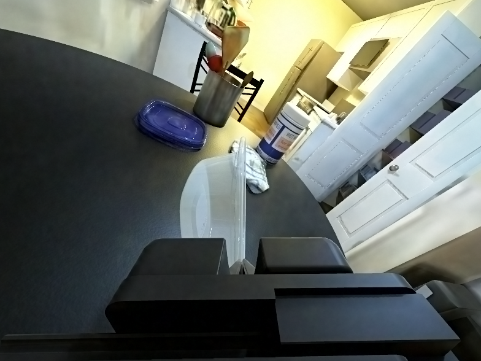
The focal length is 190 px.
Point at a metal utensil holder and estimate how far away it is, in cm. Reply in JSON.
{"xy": [226, 89], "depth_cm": 61.4}
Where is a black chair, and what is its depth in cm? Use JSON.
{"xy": [258, 83], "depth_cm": 135.5}
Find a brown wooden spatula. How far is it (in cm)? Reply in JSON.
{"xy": [229, 37], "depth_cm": 51.7}
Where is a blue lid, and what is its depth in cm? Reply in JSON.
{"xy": [184, 128], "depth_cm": 54.6}
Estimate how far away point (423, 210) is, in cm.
140.1
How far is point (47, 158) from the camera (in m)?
0.29
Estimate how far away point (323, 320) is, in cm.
3.2
